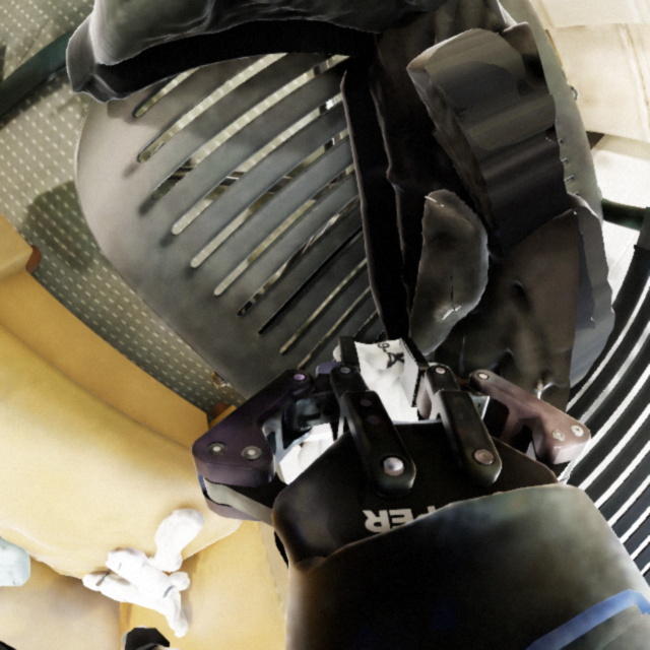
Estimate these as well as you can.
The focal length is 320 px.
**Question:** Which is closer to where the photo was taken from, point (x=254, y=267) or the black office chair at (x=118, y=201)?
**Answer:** The black office chair at (x=118, y=201)

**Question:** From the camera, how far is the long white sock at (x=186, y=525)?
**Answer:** Approx. 35.9 cm

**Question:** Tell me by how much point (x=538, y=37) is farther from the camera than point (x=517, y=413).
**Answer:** Approx. 6.2 cm

